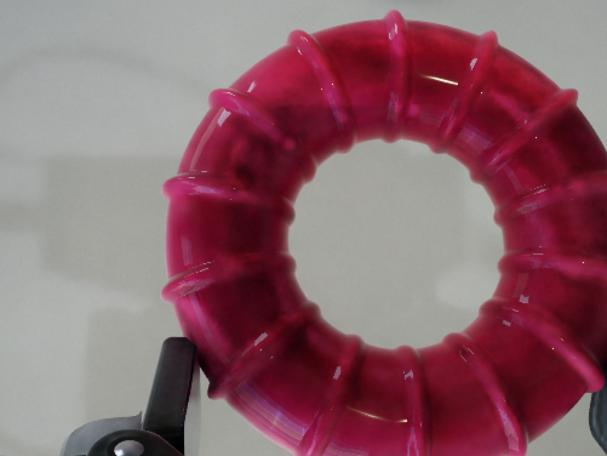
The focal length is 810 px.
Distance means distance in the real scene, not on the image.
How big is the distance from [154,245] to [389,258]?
0.317 feet

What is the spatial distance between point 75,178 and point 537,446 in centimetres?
21.6

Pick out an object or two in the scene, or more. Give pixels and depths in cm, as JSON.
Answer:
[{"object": "red ring", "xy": [439, 74], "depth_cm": 15.9}]

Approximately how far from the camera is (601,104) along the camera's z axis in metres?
0.35

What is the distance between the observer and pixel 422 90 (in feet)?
0.52

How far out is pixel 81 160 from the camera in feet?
1.10

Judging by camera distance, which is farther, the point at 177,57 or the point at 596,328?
the point at 177,57

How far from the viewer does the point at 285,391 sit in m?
0.14

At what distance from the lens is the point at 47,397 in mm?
313

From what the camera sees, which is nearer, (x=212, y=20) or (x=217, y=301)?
(x=217, y=301)

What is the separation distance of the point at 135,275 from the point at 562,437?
0.602ft

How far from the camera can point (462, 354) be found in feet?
0.49

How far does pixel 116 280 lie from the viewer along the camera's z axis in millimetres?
325

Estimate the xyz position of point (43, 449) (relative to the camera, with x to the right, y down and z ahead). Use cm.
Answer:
(-10.1, 8.6, 30.9)

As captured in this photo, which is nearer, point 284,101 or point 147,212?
point 284,101

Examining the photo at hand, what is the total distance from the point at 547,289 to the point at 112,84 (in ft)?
0.79

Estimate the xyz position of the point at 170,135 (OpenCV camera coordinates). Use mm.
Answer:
(-56, -39, 339)

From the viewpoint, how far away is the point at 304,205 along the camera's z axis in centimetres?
33.6
